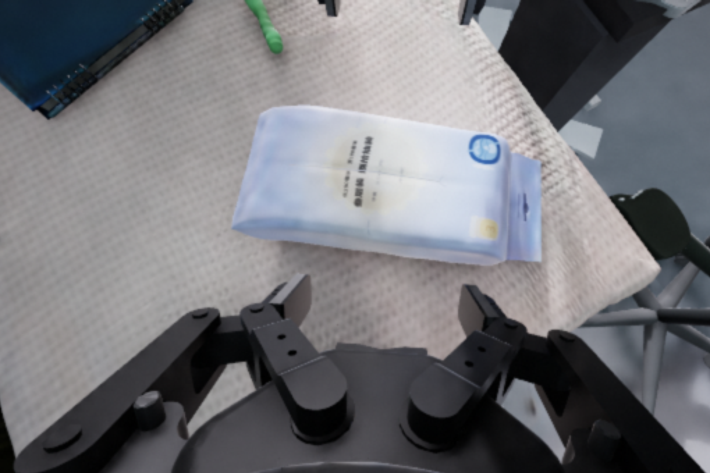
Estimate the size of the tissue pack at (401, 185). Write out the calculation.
Real span ~ 26.6 cm
Opposite edges: (246, 167), (541, 203)
Span in the image = sqrt((541 - 246)**2 + (203 - 167)**2) = 297 px
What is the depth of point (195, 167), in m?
0.274
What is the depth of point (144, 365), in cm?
7.3
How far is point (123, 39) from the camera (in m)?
0.288
